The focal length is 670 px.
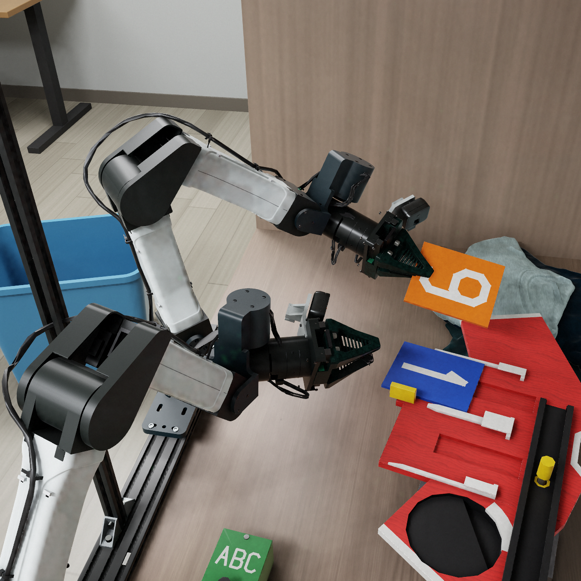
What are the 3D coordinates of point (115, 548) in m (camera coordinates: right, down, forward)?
(-0.232, 0.341, 0.889)

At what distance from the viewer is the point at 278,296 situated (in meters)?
1.338

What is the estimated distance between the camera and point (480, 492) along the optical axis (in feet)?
2.678

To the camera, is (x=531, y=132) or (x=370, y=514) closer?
(x=370, y=514)

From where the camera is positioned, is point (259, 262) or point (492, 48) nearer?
point (492, 48)

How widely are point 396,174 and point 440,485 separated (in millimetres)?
737

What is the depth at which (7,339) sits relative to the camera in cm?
207.7

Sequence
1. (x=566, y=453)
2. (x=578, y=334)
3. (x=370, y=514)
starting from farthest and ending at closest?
(x=578, y=334) > (x=370, y=514) > (x=566, y=453)

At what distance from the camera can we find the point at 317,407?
1096 mm

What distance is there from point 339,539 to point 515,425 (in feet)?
0.926

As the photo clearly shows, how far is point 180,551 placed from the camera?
0.896 metres

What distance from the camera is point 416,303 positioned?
97.3cm

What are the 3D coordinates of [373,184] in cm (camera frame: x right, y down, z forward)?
(17.4, -22.4, 141.3)

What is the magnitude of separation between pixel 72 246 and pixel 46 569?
180.3 centimetres

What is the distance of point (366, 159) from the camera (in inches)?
54.44

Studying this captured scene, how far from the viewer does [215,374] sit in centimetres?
78.2

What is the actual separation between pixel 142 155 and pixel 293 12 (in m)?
0.539
